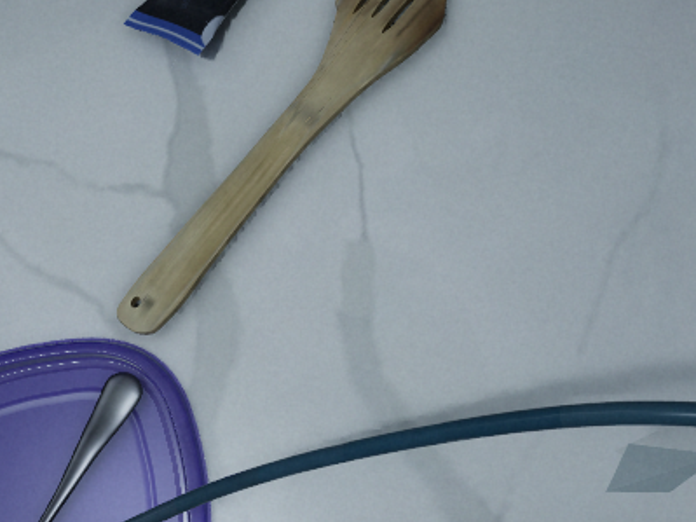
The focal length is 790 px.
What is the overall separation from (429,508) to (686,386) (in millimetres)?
166

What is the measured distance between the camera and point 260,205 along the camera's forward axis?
1.570ft

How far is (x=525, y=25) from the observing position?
508mm

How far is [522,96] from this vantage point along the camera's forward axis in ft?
1.62

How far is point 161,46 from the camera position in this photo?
1.662 feet

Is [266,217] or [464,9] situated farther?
[464,9]

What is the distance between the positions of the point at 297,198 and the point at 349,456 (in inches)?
7.63

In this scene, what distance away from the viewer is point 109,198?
48.1 cm

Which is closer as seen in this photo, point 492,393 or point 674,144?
point 492,393

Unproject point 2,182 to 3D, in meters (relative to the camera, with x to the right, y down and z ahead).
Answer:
(-0.204, -0.046, 0.484)

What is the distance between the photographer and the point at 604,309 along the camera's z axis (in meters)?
0.46

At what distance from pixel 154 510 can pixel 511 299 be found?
0.23 metres

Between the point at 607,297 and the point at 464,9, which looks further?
the point at 464,9

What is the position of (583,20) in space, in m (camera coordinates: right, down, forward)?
(0.152, -0.155, 0.509)

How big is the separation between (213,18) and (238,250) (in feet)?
0.47

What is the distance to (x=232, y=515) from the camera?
1.415 feet

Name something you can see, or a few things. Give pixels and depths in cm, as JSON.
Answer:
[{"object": "wooden spatula", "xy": [264, 164], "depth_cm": 47.6}]

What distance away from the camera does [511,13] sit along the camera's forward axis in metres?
0.51
